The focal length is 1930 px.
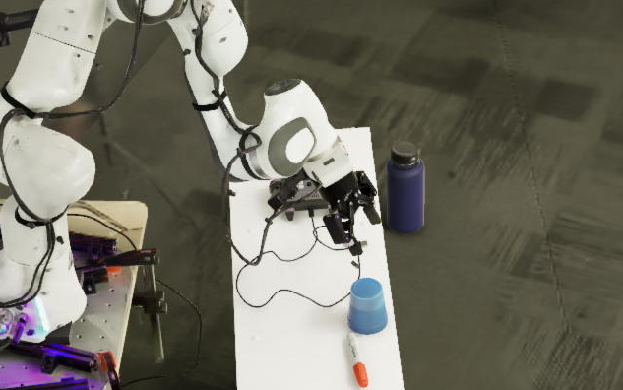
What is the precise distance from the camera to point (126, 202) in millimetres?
3650

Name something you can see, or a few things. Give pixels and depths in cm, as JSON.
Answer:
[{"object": "dark blue bottle", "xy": [407, 185], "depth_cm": 456.3}, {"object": "blue cup", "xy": [359, 313], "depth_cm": 350.2}]

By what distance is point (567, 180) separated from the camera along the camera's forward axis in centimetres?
480.0

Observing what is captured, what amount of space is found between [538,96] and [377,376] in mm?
1794

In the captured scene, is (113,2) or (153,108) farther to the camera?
(153,108)

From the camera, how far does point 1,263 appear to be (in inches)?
129.24

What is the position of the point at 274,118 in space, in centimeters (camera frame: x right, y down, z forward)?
(-6.4, -13.1, 332.6)

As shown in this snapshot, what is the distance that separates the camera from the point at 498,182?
15.760 ft

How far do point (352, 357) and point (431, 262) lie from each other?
114.8 centimetres

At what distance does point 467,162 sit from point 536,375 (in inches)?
30.25

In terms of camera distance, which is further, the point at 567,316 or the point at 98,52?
the point at 98,52

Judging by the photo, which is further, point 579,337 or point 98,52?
point 98,52

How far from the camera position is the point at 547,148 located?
4902 millimetres

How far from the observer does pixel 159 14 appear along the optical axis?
3.096 m

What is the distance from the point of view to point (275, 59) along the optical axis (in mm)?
5239

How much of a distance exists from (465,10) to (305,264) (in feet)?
6.157

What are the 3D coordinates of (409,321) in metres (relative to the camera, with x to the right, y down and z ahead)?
(0.226, 0.290, 4.432)

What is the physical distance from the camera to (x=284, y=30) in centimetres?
534.5
